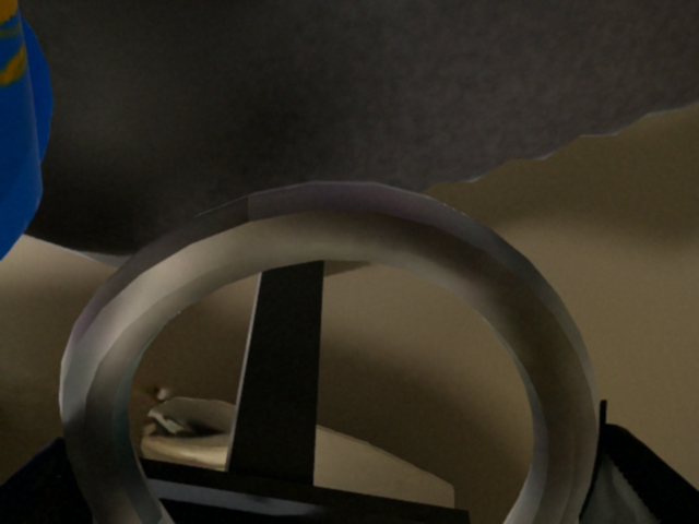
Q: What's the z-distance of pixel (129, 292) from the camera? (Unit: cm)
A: 6.9
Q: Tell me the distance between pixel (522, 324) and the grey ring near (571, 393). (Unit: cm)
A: 1.2
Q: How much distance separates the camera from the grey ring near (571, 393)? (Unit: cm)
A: 7.7
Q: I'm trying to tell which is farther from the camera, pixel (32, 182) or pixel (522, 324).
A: pixel (32, 182)
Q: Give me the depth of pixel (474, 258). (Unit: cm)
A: 6.7
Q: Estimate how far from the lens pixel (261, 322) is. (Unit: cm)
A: 51.1
